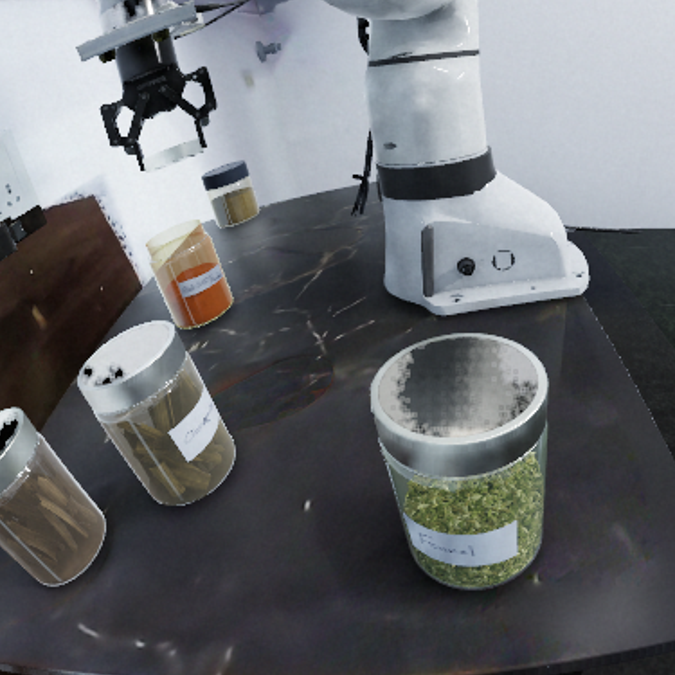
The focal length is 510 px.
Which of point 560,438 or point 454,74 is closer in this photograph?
point 560,438

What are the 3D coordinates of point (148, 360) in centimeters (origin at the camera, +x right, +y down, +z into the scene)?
(-12.0, 1.1, 31.1)

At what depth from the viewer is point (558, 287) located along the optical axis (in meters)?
0.468

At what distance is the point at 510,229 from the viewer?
459 mm

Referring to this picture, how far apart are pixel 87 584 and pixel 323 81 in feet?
7.835

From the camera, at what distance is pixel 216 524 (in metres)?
0.335

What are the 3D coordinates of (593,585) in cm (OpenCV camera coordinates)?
(13.5, 12.9, 22.2)

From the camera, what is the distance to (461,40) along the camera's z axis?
420 mm

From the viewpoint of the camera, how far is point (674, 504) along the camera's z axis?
247 mm

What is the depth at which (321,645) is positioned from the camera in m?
0.238

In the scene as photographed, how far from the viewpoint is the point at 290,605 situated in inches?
10.43

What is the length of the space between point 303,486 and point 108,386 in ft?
0.489

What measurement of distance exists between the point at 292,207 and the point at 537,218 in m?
0.578

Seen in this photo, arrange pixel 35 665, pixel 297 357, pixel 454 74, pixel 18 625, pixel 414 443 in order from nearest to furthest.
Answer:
pixel 414 443 < pixel 35 665 < pixel 18 625 < pixel 454 74 < pixel 297 357

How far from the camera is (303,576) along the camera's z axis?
0.280 meters

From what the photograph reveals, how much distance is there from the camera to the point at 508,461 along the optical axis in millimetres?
190

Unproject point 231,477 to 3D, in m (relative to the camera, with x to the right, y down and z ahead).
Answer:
(-0.082, 0.103, 0.371)

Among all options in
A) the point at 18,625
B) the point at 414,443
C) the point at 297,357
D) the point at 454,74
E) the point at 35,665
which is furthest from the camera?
the point at 297,357

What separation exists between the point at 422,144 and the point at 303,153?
2.176m

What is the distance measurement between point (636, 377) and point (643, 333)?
0.892 ft

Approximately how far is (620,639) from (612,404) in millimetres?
186

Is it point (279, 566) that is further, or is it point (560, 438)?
point (560, 438)

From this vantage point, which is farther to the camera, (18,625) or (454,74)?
(454,74)
